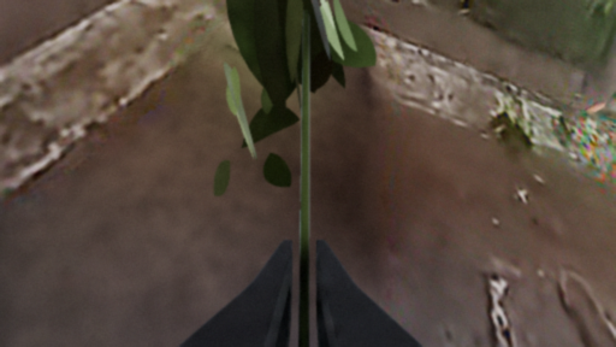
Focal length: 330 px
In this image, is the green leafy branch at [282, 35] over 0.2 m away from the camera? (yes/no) No
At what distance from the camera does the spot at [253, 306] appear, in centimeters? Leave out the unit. 6.6
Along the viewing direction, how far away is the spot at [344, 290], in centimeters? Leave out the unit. 7.3
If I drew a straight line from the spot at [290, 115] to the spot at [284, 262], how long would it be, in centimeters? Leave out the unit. 8.5
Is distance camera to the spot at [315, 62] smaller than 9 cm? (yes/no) No
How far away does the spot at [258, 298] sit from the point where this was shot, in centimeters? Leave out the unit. 7.0
